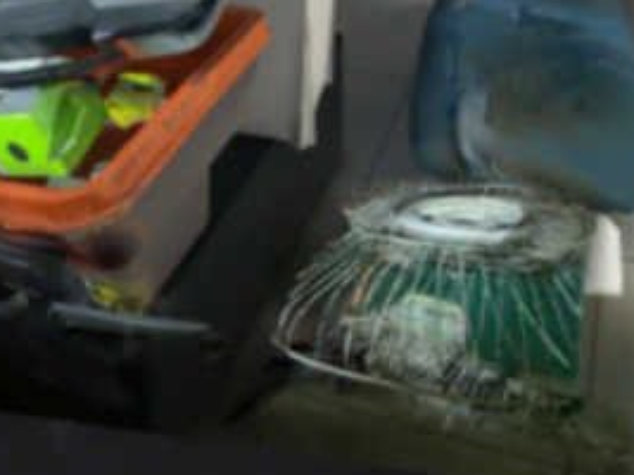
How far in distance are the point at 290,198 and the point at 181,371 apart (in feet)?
0.893

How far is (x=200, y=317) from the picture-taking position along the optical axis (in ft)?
2.163

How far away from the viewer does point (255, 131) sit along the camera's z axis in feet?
2.395

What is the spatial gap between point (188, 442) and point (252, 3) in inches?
14.95

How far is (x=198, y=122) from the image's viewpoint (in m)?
0.461

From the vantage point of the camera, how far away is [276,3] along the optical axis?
0.591 meters

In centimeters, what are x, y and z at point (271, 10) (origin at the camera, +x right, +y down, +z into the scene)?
(-4.4, -20.4, 59.9)

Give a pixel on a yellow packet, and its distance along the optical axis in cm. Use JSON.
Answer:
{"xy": [136, 105], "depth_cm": 47.0}

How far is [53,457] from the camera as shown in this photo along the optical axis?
0.445m

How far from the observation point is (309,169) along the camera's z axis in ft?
2.859

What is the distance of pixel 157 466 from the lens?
441 mm

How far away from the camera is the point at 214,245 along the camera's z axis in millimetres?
648

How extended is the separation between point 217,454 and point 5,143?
0.252 m

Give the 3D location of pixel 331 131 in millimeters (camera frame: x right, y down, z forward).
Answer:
(13, -144, 918)
